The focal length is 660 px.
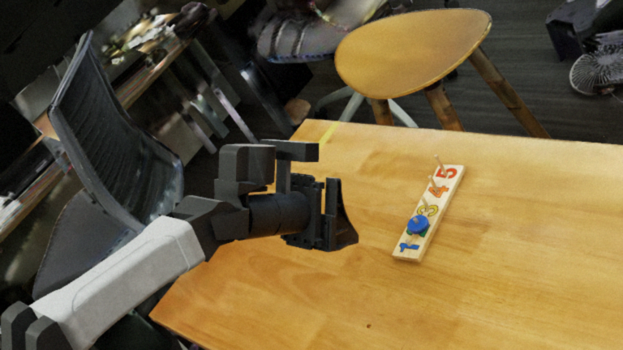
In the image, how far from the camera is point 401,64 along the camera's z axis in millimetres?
1537

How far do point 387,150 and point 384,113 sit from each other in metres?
0.28

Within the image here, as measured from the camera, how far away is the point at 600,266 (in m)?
0.95

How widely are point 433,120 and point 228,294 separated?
1.59 m

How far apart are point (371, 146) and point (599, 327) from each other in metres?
0.65

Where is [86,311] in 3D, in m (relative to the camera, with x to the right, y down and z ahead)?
(-0.230, 0.139, 0.678)

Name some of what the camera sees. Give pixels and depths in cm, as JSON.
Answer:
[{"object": "wooden stool", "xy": [393, 45], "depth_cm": 160.9}, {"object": "wooden peg stand", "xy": [435, 189], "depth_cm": 119.9}]

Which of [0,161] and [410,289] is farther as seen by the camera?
[0,161]

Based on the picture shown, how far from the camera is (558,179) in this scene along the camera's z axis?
43.35 inches

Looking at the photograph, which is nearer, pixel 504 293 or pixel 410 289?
pixel 504 293

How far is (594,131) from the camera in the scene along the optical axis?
221.5 cm

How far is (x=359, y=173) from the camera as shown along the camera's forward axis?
1376mm

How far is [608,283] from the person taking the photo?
3.034 ft

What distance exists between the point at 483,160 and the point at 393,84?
0.35 meters

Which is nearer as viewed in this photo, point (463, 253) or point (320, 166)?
point (463, 253)

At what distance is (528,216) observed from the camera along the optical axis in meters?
1.08

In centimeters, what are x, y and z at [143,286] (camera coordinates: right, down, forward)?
(-18.4, 12.2, 72.6)

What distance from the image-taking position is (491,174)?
118.6cm
